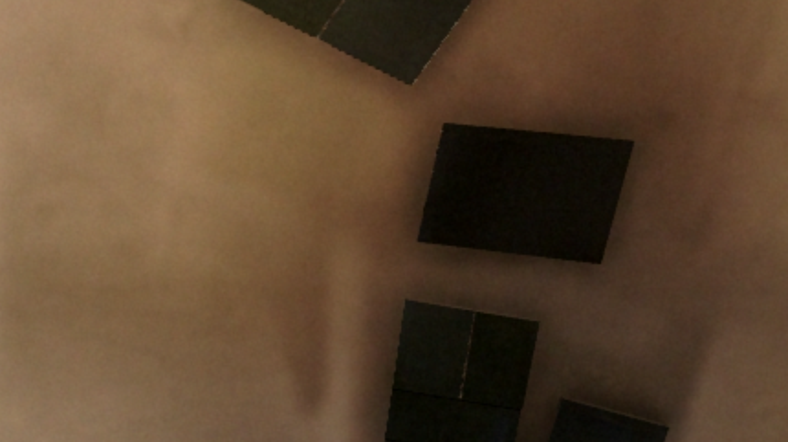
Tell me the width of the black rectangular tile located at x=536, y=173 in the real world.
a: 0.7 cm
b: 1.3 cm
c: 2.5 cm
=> c
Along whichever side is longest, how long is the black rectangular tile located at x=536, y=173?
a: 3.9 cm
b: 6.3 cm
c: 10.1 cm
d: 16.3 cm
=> a
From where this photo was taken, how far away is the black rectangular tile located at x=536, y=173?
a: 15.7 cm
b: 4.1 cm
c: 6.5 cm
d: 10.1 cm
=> a
